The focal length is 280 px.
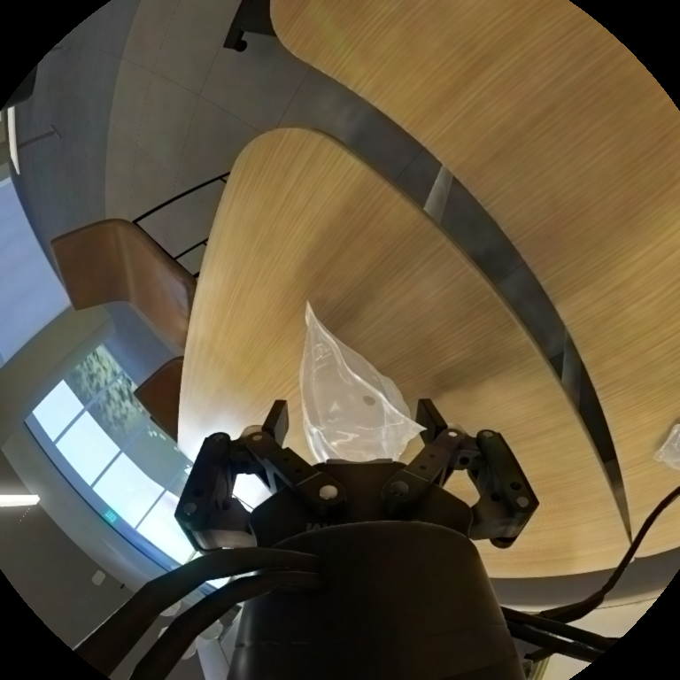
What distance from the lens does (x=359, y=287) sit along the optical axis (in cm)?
16.1

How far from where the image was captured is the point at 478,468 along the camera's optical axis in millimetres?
127

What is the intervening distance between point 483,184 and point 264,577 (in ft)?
0.471

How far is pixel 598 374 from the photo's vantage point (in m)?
0.115

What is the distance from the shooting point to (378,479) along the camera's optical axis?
10.5cm

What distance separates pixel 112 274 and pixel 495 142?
1.220 metres

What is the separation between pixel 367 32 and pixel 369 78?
0.025 m

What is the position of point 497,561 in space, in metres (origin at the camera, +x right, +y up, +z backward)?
(0.320, -0.452, -0.386)

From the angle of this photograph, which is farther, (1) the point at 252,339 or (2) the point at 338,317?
(1) the point at 252,339

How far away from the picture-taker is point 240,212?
0.163 metres

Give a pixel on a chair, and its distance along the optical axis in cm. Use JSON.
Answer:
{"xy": [103, 257], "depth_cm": 73.9}

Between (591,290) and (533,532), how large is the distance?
0.357m

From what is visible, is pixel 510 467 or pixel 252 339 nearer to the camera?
pixel 510 467

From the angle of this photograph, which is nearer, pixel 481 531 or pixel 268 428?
pixel 481 531

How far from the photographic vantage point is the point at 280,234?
0.161 meters

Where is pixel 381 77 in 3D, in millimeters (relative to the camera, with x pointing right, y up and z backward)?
(18, 112, -82)

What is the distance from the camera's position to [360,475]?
10.8 centimetres

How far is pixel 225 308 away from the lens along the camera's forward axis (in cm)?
23.4
